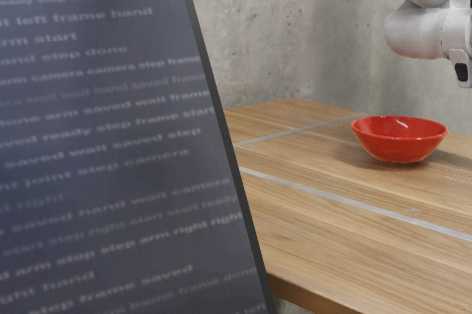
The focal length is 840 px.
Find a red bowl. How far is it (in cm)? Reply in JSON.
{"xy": [419, 134], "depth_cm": 147.0}
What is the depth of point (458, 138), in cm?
156.5
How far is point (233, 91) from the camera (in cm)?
179.1
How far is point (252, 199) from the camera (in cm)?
120.4
